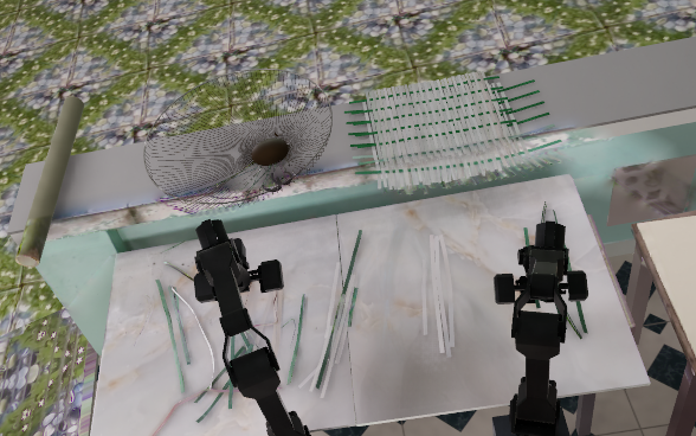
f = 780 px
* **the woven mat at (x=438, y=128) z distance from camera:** 2.01 m.
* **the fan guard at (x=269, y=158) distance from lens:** 2.01 m.
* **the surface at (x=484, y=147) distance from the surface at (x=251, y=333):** 0.73 m.
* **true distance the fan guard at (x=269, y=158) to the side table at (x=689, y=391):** 1.13 m.
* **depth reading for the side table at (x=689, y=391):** 1.73 m.
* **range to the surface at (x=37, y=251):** 1.86 m.
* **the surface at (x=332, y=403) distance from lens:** 1.66 m.
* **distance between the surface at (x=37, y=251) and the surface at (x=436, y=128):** 1.04 m.
